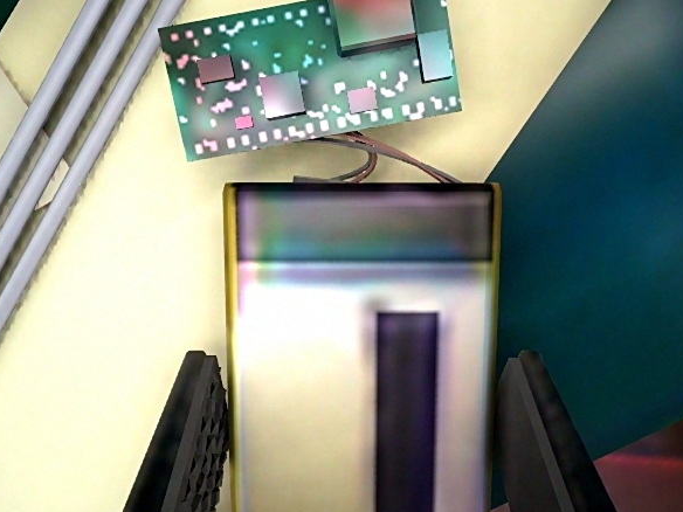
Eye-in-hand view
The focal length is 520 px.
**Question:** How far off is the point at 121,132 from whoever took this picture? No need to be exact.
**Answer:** roughly 13 cm

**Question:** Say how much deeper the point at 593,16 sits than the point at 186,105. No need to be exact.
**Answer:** roughly 3 cm

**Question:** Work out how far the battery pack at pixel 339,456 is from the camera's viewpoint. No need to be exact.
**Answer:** roughly 11 cm

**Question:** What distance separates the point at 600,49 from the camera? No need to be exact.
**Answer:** roughly 13 cm

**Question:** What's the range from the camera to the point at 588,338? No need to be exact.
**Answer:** roughly 14 cm

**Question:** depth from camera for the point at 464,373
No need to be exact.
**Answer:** roughly 11 cm

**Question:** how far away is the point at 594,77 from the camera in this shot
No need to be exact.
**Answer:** roughly 13 cm

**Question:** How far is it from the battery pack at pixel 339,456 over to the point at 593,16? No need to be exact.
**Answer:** roughly 12 cm

